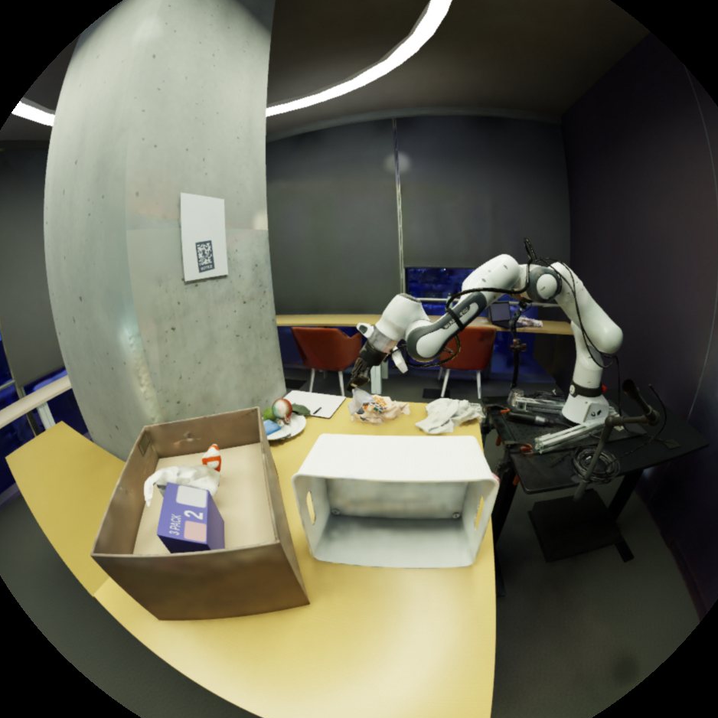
The distance from the camera to the white plastic bin @ (377, 494) is 0.68 m.
Weighing the white cloth @ (440, 409) against the chair @ (322, 344) for camera distance, the nearer is the white cloth.
The point at (127, 405) lies at roughly 0.74 m from the camera.
The distance separating the point at (127, 405) and the chair @ (322, 344) is roughly 2.01 m.
The white cloth @ (440, 409) lies at a distance from the white board @ (321, 400) of about 0.54 m.
The direct distance between the point at (389, 602) and the purple box @ (184, 517) works out to 0.44 m.
Of the white board @ (321, 400) and the purple box @ (184, 517), the more distant from the viewpoint is the white board.
The picture puts the point at (510, 480) at a depth of 1.01 m.
